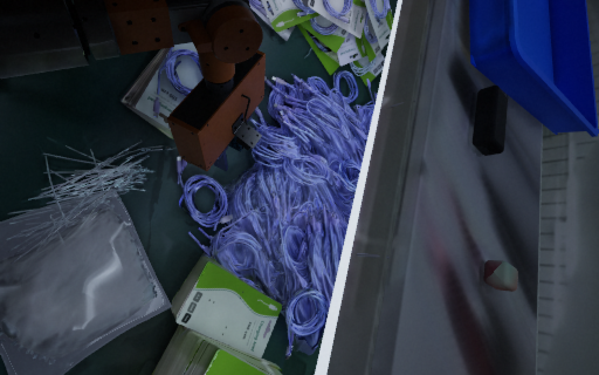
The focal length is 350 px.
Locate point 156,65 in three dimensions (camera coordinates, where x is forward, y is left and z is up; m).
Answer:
(0.579, 0.238, 0.203)

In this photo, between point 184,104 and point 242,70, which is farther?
point 242,70

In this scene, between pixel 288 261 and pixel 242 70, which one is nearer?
pixel 242 70

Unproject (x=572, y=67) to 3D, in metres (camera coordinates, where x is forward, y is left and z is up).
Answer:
(0.540, -0.423, 0.186)

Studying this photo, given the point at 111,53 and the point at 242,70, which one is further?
the point at 242,70

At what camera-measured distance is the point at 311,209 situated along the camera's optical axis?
2.298 feet

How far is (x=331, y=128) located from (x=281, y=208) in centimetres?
19.5

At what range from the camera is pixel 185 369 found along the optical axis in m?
0.470

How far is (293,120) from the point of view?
2.319ft

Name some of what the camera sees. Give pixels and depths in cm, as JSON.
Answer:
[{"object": "coiled purple cable", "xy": [179, 166], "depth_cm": 59.3}]

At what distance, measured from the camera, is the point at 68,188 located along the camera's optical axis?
0.499 m

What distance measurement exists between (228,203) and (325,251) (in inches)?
7.97

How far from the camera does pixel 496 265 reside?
334mm

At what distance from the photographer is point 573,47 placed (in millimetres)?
544

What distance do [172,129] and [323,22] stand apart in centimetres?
55.7

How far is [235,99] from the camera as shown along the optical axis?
45.2 cm

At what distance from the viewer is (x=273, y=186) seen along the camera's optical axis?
64.8 centimetres

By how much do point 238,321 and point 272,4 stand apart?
63.8 cm
